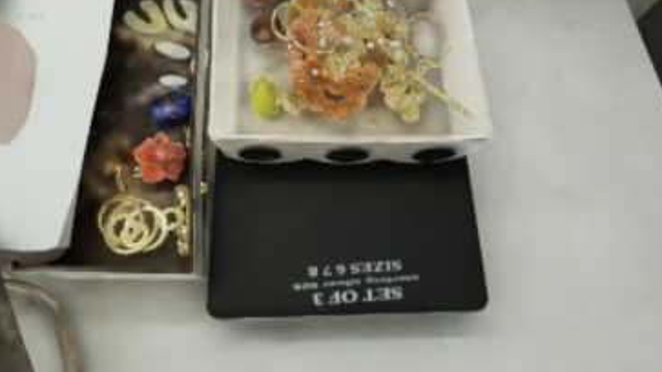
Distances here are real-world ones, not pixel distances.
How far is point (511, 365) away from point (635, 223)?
0.309 feet

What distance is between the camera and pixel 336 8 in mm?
222

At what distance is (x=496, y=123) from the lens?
274 millimetres

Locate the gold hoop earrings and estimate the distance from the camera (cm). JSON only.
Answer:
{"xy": [112, 243], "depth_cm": 19.6}

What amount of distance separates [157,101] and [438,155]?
0.121m

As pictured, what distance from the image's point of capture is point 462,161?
8.97 inches

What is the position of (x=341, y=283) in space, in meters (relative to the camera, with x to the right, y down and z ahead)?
(0.003, 0.036, 0.209)

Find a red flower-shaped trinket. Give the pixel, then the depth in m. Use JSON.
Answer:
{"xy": [155, 152], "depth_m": 0.198}

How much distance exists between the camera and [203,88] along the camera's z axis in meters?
0.217

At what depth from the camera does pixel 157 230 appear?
0.197 metres

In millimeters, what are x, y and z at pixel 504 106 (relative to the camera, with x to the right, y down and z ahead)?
(91, -45, 277)

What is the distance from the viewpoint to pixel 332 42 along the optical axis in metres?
0.216

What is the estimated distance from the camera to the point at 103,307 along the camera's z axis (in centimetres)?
22.9

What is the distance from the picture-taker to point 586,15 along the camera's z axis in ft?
0.984
